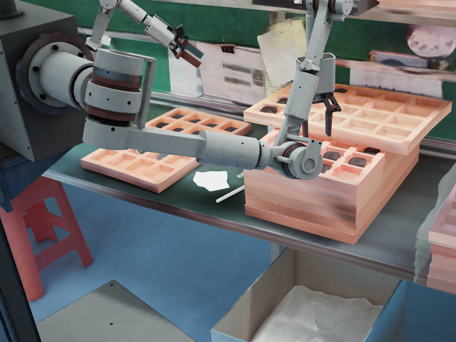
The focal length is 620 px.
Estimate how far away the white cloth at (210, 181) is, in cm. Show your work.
True size ≈ 10.3 cm
Endpoints: (193, 181), (226, 181)
Size in pixels = 226 − 193 = 33 px
Distance from the camera = focal length × true size ÷ size in pixels = 620 × 10.3 ÷ 33 = 193.5 cm
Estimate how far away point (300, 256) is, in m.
1.922
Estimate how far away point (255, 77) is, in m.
2.134
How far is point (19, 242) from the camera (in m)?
2.563
